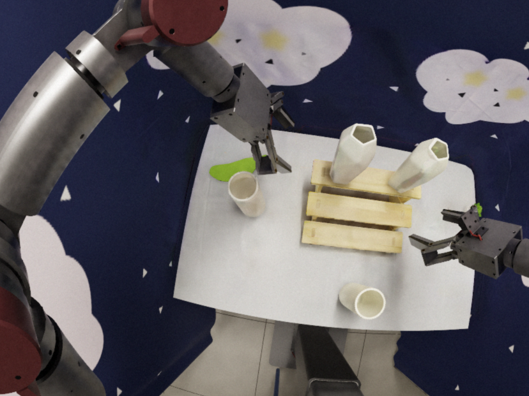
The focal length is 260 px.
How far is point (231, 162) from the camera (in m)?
0.84
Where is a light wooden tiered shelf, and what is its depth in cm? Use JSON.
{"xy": [331, 234], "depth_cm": 73.4}
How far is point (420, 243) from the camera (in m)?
0.42
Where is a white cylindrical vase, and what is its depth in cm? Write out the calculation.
Position in the image: (248, 184)
Edge pixels: (234, 200), (260, 188)
Span in the image = sqrt((260 - 234)^2 + (200 - 188)^2) = 29 px
Real span ≈ 7.2 cm
Distance from the camera = focal length * real span / span in the image = 260 * 7.2 / 29 = 64.6 cm
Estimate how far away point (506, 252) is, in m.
0.27
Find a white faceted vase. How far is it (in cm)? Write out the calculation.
Position in the image: (360, 135)
Edge pixels: (336, 149), (372, 159)
Span in the image = sqrt((372 - 336)^2 + (159 - 149)^2) = 37 px
Real span ≈ 7.4 cm
Distance from the camera = focal length * real span / span in the image = 260 * 7.4 / 37 = 52.0 cm
